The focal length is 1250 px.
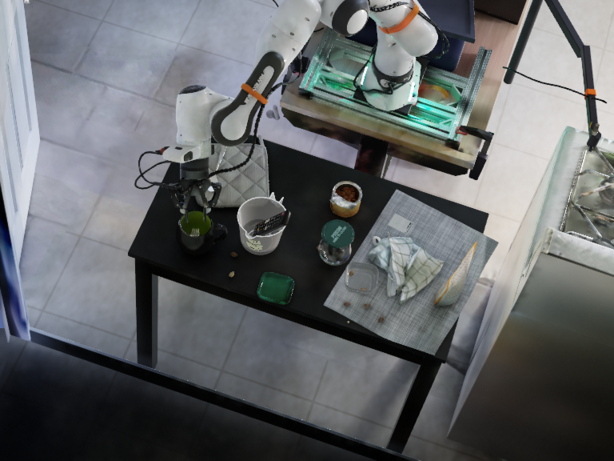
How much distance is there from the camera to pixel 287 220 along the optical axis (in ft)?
10.844

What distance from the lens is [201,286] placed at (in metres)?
3.424

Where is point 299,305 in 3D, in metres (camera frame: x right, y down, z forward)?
(-0.020, 0.200, 3.344)

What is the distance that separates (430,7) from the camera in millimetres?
3783

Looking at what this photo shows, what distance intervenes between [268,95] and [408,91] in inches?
26.74

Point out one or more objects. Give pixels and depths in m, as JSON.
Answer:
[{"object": "green lid", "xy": [338, 231], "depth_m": 3.345}, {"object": "checked towel", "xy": [396, 251], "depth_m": 3.412}, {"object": "opened yellow can", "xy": [336, 204], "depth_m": 3.471}]

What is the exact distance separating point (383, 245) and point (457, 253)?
21.2cm

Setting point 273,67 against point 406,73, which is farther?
point 406,73

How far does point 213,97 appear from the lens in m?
3.150

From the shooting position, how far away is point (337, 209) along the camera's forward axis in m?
3.485

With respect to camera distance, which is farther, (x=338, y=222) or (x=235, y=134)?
(x=338, y=222)

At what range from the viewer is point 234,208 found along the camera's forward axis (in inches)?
137.30

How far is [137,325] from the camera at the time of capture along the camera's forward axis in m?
3.740

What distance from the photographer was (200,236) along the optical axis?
3.300 metres

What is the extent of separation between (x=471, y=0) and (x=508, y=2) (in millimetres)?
135

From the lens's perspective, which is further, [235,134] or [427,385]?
[427,385]

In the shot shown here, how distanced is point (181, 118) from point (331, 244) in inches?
20.86

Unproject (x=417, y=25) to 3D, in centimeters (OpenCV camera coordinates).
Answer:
(29.7, -55.0, 334.5)
